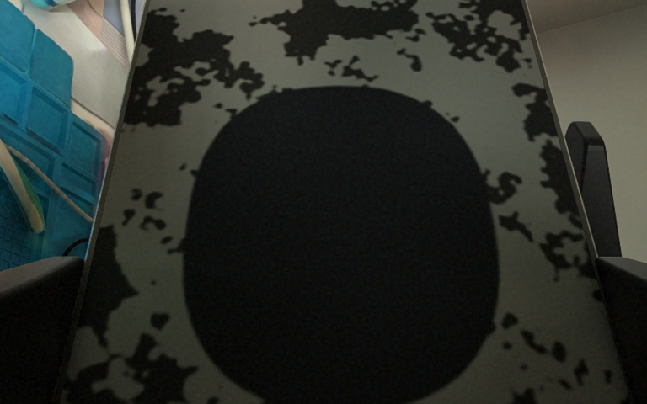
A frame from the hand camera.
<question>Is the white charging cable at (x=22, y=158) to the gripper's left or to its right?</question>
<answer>Left</answer>
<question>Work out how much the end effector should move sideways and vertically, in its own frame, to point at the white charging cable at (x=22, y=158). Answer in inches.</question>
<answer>Left: 7.9 in / down: 2.0 in</answer>
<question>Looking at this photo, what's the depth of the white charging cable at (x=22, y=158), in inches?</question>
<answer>Roughly 15.2 in</answer>
